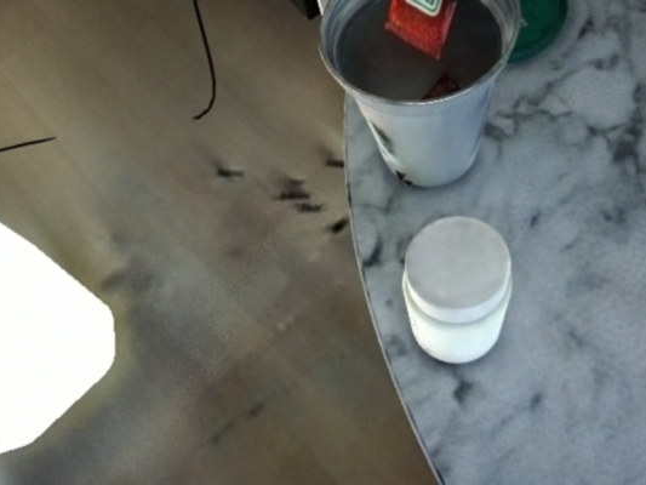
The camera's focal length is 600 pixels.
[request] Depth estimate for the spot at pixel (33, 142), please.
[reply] 148.7 cm
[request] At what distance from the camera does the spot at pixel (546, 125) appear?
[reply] 39.1 cm
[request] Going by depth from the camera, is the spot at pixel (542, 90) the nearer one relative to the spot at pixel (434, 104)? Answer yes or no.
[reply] no
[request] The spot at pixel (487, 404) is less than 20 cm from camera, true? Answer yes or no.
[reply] no
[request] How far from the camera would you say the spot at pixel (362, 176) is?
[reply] 40.4 cm
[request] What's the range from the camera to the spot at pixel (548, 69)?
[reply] 40.7 cm
